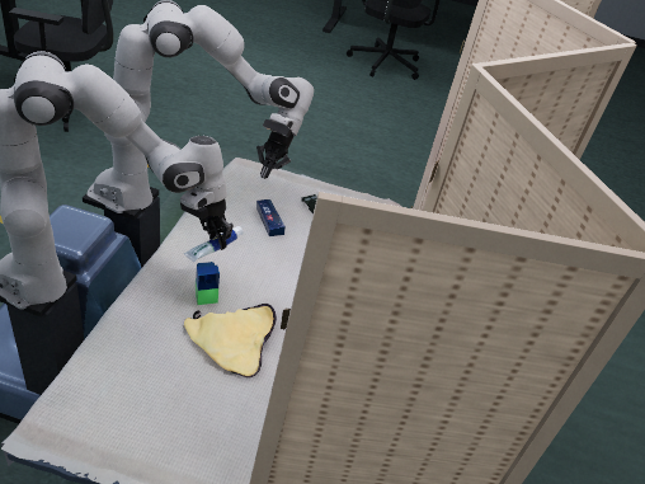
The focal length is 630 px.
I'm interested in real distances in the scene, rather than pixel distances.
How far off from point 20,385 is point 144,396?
727mm

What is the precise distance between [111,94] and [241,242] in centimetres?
80.2

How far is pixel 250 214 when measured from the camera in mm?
2286

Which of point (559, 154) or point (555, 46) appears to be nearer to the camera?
point (559, 154)

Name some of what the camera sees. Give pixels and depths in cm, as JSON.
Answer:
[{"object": "blue green block", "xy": [210, 271], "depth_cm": 185.0}, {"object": "dark blue box", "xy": [273, 222], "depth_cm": 221.0}, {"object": "toothpaste tube", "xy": [207, 247], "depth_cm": 183.4}, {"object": "yellow cloth", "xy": [239, 341], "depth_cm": 179.1}]

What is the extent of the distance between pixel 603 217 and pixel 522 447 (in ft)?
1.442

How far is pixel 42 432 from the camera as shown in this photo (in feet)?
4.994

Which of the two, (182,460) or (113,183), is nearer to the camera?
(182,460)

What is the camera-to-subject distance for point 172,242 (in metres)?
2.100

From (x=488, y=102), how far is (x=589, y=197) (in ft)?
0.993

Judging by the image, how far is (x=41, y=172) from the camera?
1630 millimetres

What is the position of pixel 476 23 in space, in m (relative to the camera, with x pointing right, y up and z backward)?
(0.442, 0.625, -1.801)

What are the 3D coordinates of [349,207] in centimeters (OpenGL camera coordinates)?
(3.4, 4.3, -78.0)

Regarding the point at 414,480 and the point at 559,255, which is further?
the point at 414,480

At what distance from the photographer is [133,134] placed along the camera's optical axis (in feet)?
5.427

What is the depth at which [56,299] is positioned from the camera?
182.2 centimetres

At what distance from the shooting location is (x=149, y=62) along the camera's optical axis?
73.61 inches

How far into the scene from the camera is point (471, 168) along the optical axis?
1212 millimetres
